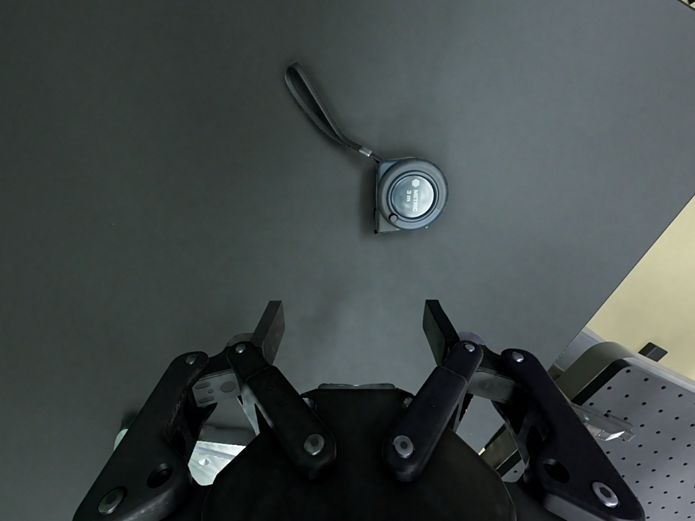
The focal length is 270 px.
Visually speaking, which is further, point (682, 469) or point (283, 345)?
point (682, 469)

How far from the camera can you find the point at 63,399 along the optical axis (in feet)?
1.151

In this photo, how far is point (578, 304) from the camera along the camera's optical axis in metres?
0.290

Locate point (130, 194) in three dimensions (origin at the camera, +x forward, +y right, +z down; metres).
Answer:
(0.252, -0.200, -0.062)

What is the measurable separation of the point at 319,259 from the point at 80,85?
24.2 centimetres

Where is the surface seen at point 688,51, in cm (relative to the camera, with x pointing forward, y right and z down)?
(20.2, 27.2, -16.6)

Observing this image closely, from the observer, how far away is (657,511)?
42.6 centimetres

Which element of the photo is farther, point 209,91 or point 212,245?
point 212,245

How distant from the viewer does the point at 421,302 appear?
0.292 metres

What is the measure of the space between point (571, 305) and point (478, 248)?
0.438ft

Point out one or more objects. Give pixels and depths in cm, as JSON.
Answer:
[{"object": "tape measure", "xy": [420, 186], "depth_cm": 21.4}]

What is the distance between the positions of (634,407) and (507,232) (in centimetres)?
31.1

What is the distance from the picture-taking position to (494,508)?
68 mm

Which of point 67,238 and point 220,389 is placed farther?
point 67,238

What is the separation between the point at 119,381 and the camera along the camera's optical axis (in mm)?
339

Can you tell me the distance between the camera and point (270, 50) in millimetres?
207

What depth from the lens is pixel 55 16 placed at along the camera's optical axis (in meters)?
0.202

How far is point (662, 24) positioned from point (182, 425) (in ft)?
1.304
